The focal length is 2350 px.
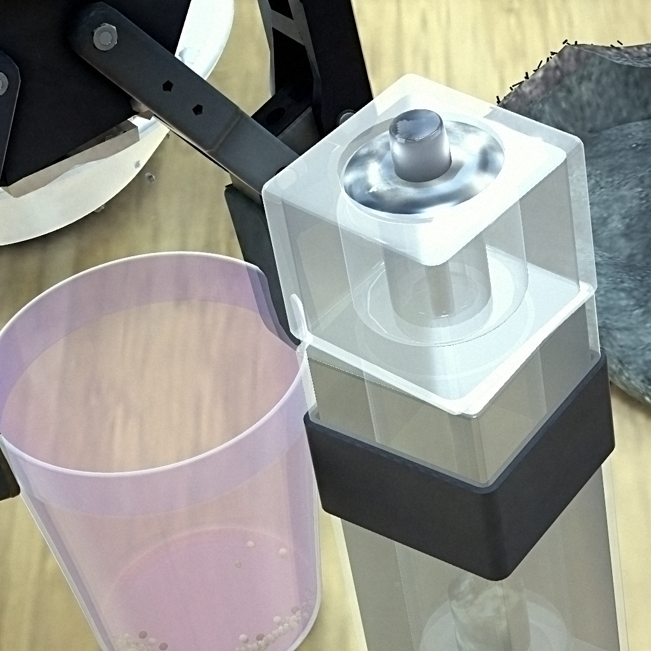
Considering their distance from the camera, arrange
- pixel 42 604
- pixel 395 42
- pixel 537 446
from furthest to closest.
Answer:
pixel 395 42, pixel 42 604, pixel 537 446

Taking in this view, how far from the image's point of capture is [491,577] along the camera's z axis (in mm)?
471

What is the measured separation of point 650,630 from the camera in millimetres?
547

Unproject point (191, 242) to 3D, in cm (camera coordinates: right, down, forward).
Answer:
(-3.9, -2.4, 68.5)

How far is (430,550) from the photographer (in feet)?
1.568

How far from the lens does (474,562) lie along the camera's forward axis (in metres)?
0.471

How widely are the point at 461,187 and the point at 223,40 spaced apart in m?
0.251

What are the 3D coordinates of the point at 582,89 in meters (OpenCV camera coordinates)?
(0.072, -0.066, 0.658)

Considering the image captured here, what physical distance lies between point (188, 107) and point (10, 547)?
15.7 cm

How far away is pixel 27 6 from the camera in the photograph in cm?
47.6

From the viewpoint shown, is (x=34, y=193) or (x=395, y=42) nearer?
(x=34, y=193)

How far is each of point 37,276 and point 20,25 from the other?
0.213 meters

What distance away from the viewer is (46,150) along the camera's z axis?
0.490 metres

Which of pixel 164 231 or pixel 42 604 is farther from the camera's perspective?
pixel 164 231

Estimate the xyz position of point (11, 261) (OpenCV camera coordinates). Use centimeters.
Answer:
(-9.2, -1.9, 69.1)

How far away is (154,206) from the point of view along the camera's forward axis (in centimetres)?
70.0

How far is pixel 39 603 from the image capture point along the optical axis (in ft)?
1.912

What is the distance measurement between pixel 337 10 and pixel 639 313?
14.6cm

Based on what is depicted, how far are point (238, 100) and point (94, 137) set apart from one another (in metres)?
0.245

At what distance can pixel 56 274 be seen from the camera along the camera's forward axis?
0.683 meters

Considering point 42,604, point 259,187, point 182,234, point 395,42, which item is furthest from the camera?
point 395,42

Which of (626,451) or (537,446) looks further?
(626,451)

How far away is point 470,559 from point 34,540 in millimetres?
166
